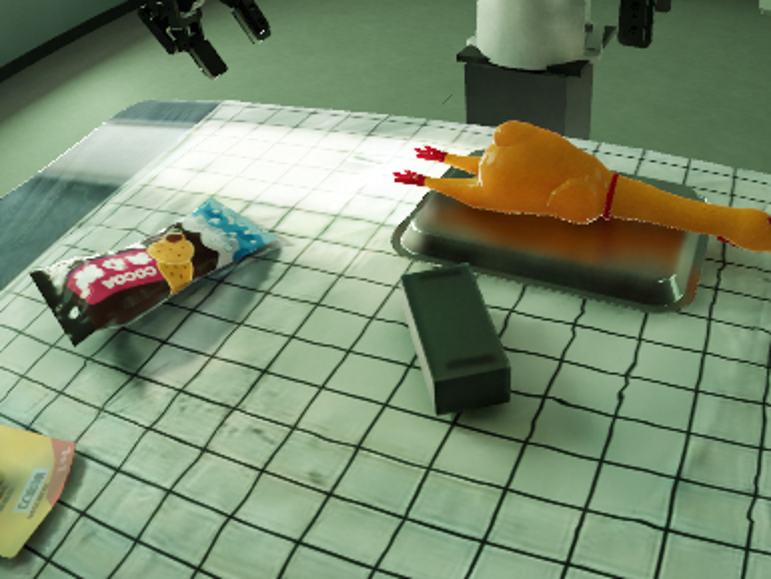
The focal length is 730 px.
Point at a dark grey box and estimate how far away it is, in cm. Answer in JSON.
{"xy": [445, 317], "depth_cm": 47.4}
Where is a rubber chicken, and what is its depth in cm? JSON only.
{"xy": [587, 193], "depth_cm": 55.9}
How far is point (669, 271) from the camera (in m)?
0.535
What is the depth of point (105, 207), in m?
0.680
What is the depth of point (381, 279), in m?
0.569
